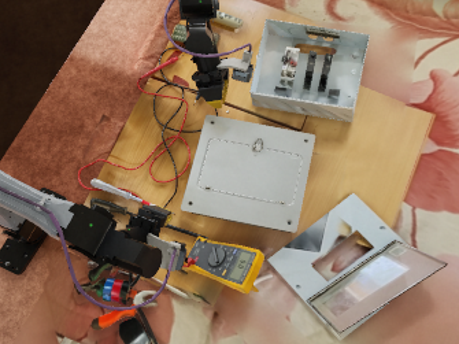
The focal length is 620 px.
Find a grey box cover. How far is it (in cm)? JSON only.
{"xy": [239, 188], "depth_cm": 140.4}
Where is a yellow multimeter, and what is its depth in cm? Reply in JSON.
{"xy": [241, 273], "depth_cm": 127.4}
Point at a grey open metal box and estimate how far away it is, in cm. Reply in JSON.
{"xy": [321, 95], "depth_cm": 155.6}
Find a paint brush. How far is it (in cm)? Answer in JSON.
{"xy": [129, 333], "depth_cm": 132.8}
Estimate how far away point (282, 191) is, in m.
1.40
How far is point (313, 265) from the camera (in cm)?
139.9
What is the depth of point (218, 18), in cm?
160.1
